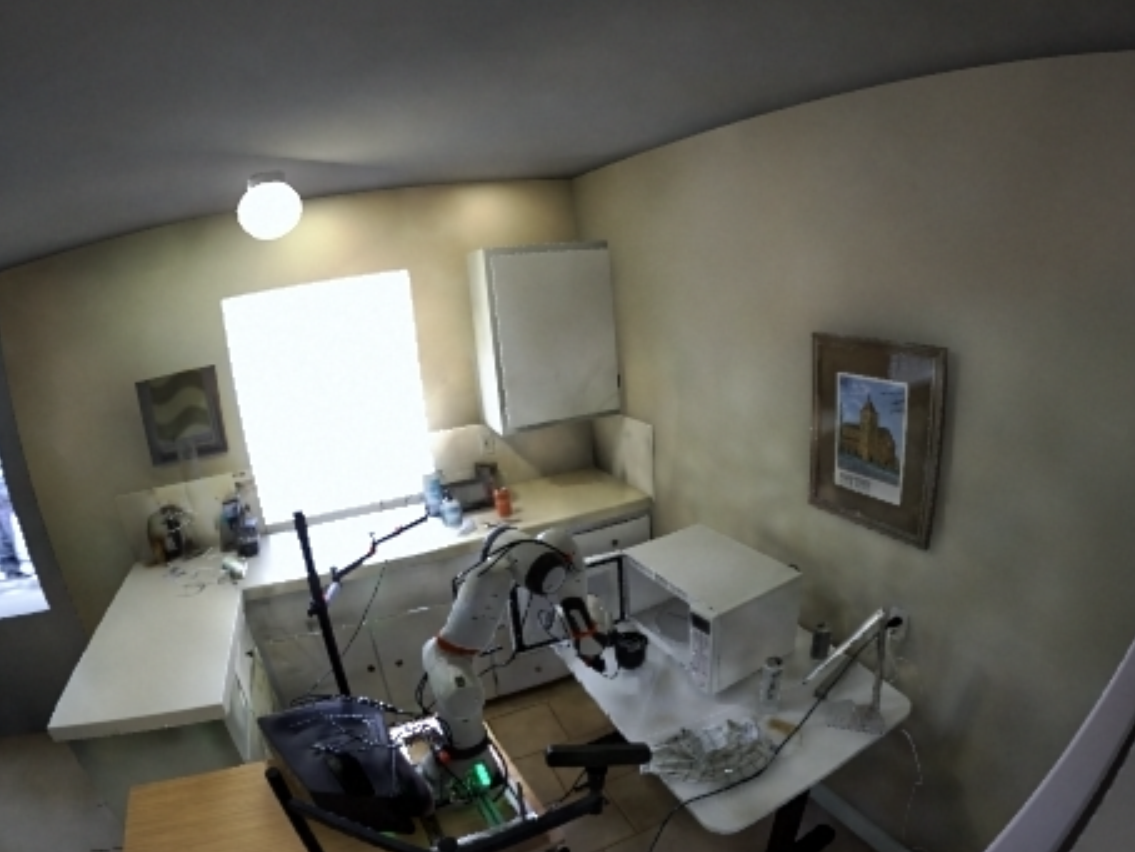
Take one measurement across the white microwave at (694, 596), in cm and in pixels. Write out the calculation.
Real size ~ 44.6 cm
Edge pixels: (657, 645), (736, 542)
Size in the image = sqrt((736 - 657)**2 + (645 - 542)**2) = 130 px
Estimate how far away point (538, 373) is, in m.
2.642
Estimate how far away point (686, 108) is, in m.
1.545
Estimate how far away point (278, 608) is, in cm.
220.6
